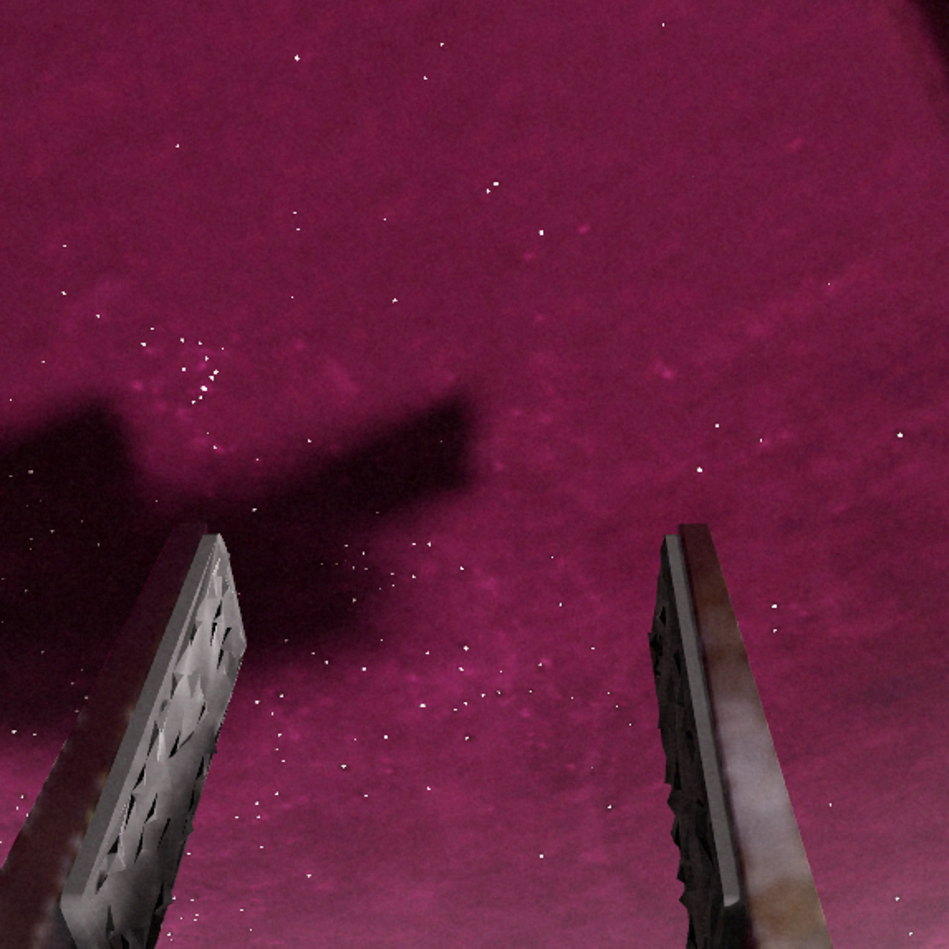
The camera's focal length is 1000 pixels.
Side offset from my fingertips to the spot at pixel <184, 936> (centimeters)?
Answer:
9 cm to the left
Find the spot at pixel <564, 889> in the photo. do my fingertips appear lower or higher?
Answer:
Higher
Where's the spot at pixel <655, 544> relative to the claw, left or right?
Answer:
Right
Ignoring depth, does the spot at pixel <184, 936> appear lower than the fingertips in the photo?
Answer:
Yes
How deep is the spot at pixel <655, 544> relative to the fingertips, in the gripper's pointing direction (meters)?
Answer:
About 0.06 m
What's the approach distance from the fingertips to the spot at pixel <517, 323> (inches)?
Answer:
About 2 in
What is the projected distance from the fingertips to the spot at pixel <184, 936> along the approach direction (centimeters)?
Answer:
About 5 cm
